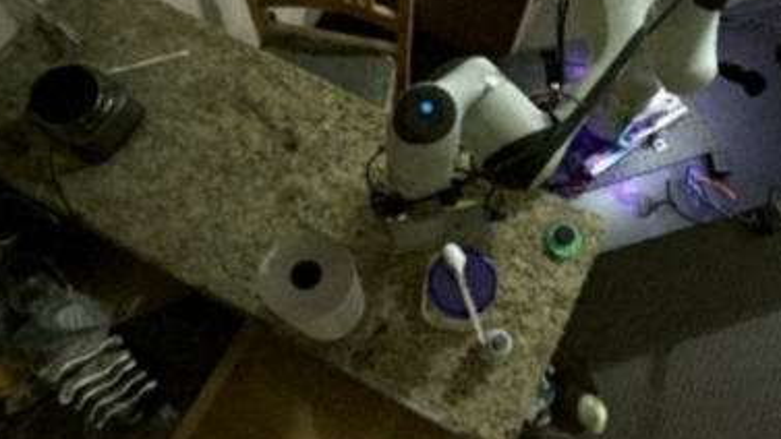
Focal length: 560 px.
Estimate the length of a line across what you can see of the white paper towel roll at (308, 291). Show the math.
Real span ≈ 12.7 cm
Edge pixels: (281, 318), (348, 252)
Span in pixels = √((348 - 281)² + (318 - 252)²) = 94 px
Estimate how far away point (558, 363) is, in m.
1.79
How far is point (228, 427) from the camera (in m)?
1.06
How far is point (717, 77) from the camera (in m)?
1.55
